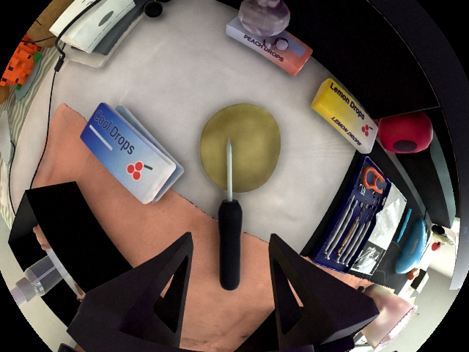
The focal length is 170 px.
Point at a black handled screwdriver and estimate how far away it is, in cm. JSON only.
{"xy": [231, 243], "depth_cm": 13.5}
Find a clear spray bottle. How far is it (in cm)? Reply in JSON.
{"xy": [63, 272], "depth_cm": 9.6}
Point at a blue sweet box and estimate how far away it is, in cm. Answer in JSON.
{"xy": [107, 129], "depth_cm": 10.6}
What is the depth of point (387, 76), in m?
0.098
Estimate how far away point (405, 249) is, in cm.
18.6
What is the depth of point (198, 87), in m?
0.144
